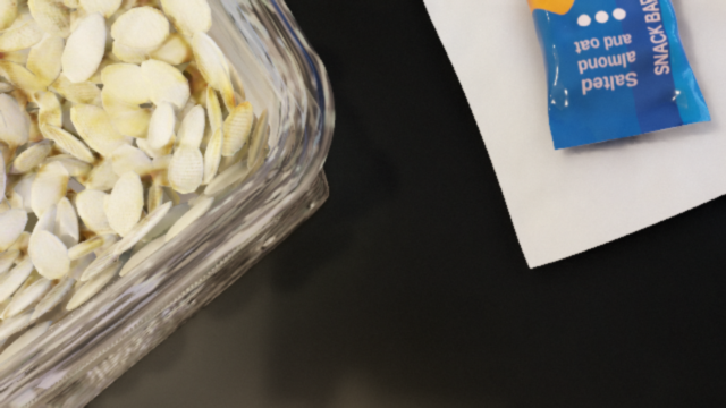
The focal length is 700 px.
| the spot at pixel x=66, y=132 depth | 18.9cm. |
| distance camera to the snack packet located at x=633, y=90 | 21.1cm. |
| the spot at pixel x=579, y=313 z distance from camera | 21.8cm. |
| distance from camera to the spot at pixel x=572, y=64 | 21.0cm. |
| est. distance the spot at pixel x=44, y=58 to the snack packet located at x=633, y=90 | 17.0cm. |
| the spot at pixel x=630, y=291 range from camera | 21.8cm. |
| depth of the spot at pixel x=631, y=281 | 21.9cm. |
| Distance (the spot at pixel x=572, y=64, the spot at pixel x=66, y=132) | 14.6cm. |
